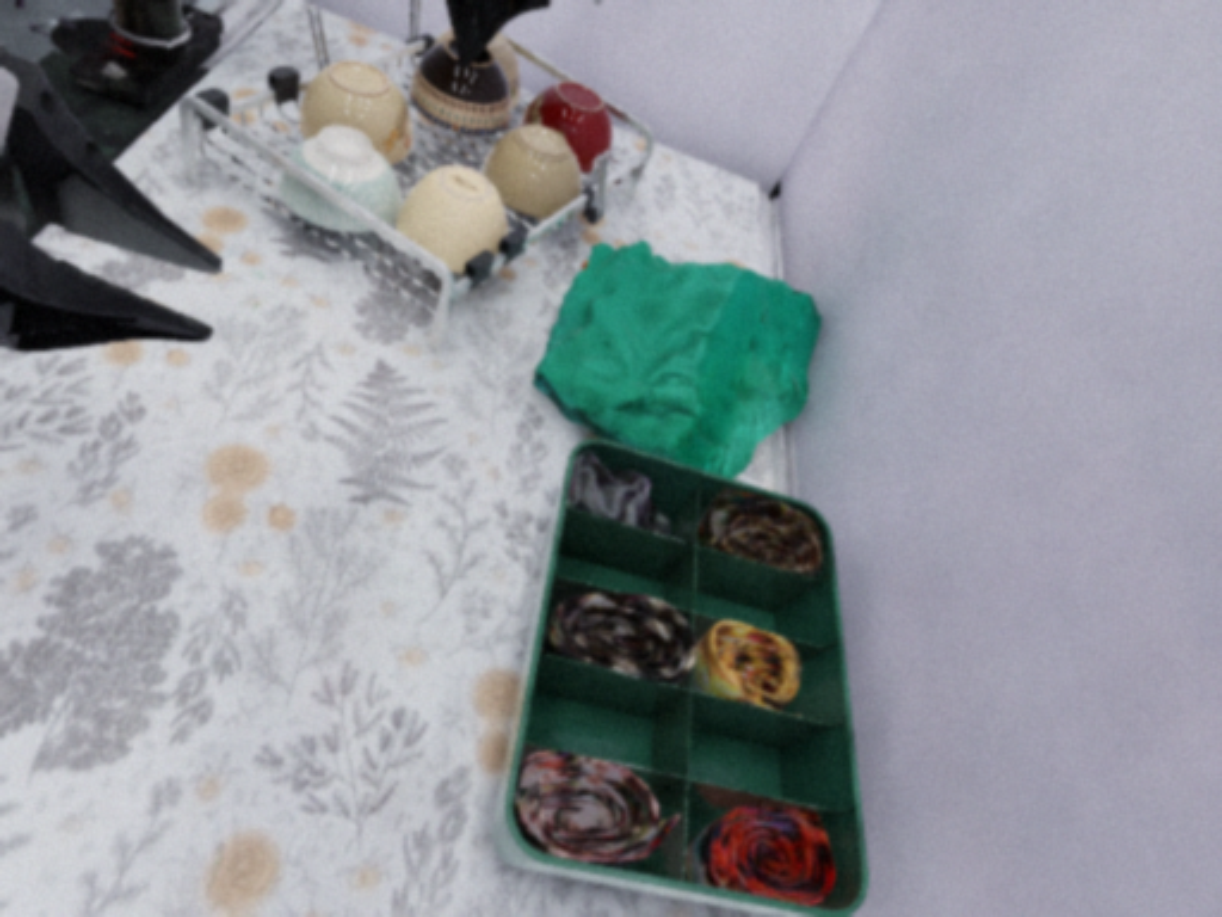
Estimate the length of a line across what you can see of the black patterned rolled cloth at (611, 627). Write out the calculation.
Real span: about 10.5 cm
Opposite edges: (554, 613), (696, 649)
Apparent span = sqrt((696 - 554)^2 + (649 - 613)^2) = 146 px
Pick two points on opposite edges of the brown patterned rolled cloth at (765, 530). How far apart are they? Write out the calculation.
Real span: about 10.8 cm
Opposite edges: (704, 512), (823, 547)
Apparent span = sqrt((823 - 704)^2 + (547 - 512)^2) = 124 px
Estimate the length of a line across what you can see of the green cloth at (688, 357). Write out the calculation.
Real span: about 28.4 cm
Opposite edges: (559, 317), (806, 394)
Apparent span = sqrt((806 - 559)^2 + (394 - 317)^2) = 259 px
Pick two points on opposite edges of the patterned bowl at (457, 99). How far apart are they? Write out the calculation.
Real span: about 10.4 cm
Opposite edges: (413, 73), (510, 101)
Apparent span = sqrt((510 - 413)^2 + (101 - 73)^2) = 101 px
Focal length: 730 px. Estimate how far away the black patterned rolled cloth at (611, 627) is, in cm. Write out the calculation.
Depth = focal length * real span / apparent span = 730 * 10.5 / 146 = 52.5 cm
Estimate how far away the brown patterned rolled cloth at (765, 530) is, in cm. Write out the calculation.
Depth = focal length * real span / apparent span = 730 * 10.8 / 124 = 63.6 cm
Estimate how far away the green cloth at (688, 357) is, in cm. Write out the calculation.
Depth = focal length * real span / apparent span = 730 * 28.4 / 259 = 80.0 cm
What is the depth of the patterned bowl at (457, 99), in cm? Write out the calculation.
Depth = focal length * real span / apparent span = 730 * 10.4 / 101 = 75.2 cm
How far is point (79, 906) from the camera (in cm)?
38.9
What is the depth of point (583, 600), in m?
0.52
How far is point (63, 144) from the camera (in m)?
0.29
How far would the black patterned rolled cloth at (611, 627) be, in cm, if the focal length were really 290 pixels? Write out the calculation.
Depth = focal length * real span / apparent span = 290 * 10.5 / 146 = 20.9 cm
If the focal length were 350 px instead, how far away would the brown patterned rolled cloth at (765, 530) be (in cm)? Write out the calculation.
Depth = focal length * real span / apparent span = 350 * 10.8 / 124 = 30.5 cm
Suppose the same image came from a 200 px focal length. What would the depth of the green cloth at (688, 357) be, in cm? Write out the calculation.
Depth = focal length * real span / apparent span = 200 * 28.4 / 259 = 21.9 cm
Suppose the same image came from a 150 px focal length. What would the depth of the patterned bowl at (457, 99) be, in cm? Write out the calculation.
Depth = focal length * real span / apparent span = 150 * 10.4 / 101 = 15.4 cm
